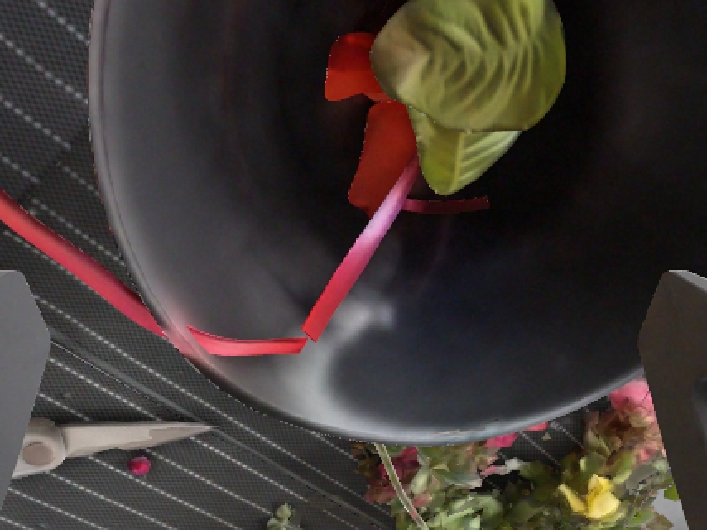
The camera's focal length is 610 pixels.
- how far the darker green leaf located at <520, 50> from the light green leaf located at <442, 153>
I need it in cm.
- ~4.7 cm
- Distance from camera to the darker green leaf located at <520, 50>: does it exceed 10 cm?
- yep
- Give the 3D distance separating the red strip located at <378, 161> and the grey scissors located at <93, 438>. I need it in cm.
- ~20.2 cm
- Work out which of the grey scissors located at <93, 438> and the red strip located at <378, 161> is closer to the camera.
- the red strip
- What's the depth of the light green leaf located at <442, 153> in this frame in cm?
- ~23.6 cm
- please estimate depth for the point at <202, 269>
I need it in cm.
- ~19.1 cm
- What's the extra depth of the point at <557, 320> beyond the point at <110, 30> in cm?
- ~10.2 cm
